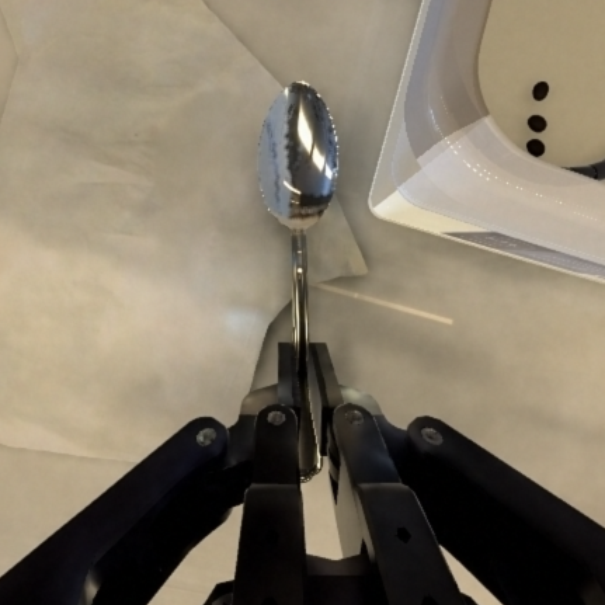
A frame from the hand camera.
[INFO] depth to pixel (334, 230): 15.7 cm
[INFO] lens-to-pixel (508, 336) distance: 18.0 cm
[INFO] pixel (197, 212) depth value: 14.8 cm
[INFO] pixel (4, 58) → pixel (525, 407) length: 35.5 cm
